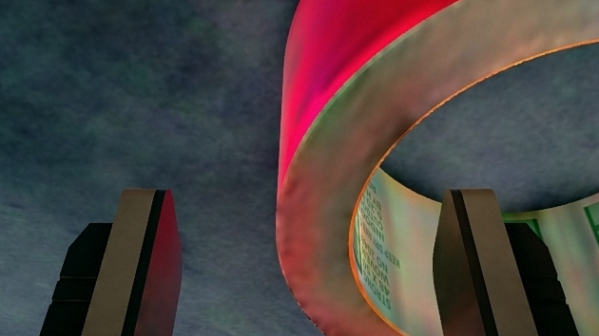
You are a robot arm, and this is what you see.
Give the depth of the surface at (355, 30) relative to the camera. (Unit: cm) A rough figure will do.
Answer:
Somewhere near 10 cm.
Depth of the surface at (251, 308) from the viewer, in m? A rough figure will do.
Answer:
I'd estimate 0.20 m.
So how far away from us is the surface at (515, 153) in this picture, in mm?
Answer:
Roughly 163 mm from the viewpoint.
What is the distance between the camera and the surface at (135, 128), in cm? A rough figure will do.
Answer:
The depth is 16 cm.
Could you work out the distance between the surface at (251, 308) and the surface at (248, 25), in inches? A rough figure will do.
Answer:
The distance is about 4 in.
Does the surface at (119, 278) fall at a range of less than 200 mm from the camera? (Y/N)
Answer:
Y
